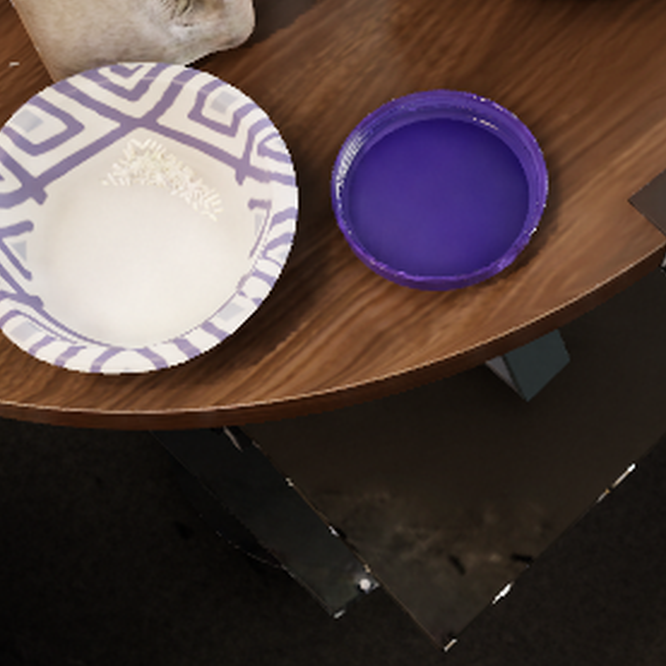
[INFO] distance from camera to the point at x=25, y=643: 157.5 centimeters
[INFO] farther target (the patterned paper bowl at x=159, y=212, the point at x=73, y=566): the point at x=73, y=566
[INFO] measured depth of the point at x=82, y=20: 53.7 centimeters
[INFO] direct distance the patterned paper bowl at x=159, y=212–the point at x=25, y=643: 115.5 centimeters
